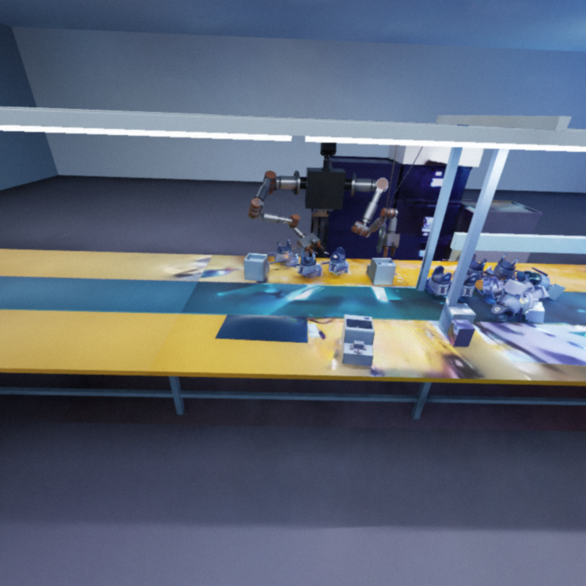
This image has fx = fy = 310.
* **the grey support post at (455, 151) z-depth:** 1.60 metres
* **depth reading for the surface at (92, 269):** 2.10 metres
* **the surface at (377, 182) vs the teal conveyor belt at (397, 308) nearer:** The teal conveyor belt at (397, 308)
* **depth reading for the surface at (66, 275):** 2.02 metres
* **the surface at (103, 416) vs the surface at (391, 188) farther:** The surface at (391, 188)
